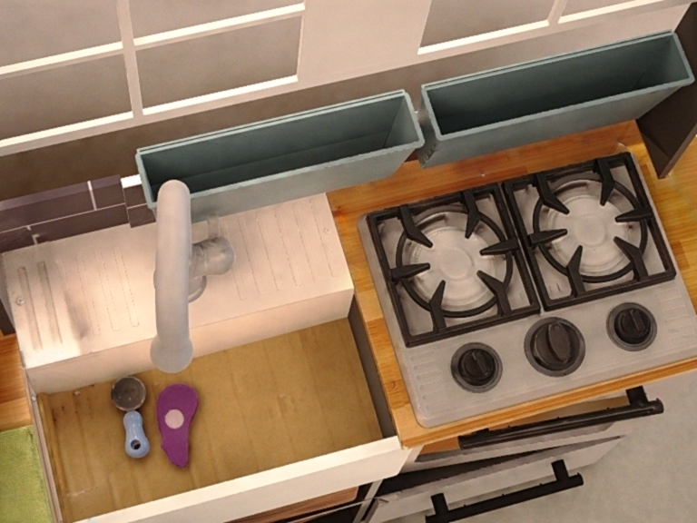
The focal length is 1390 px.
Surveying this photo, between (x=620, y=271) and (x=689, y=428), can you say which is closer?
(x=620, y=271)

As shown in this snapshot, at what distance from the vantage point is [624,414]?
4.479 feet

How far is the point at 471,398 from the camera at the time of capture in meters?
1.30

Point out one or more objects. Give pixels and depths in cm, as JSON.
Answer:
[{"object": "tap spout", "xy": [175, 357], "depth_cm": 112.6}, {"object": "knob", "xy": [470, 368], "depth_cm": 129.2}, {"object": "purple utensil", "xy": [184, 400], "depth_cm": 138.0}, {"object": "tap lever", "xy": [221, 265], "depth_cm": 127.9}]

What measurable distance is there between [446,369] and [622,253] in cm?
21.1

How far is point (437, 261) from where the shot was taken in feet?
4.38

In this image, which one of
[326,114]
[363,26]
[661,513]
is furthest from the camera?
[661,513]

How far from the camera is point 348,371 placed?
1.41 m

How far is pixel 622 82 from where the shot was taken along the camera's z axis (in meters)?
1.34

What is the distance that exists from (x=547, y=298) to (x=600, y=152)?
179mm

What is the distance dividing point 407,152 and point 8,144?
1.144 feet

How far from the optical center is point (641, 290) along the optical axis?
1.35 metres

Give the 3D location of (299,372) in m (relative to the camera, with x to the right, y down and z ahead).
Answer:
(-0.049, 0.112, 1.403)

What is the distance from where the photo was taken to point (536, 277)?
133.4cm

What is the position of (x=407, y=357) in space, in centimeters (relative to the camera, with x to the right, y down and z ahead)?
(5.5, 9.0, 130.6)

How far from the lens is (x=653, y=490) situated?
183.7 cm

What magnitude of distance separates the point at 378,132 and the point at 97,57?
13.54 inches

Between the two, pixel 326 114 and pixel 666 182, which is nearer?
pixel 326 114
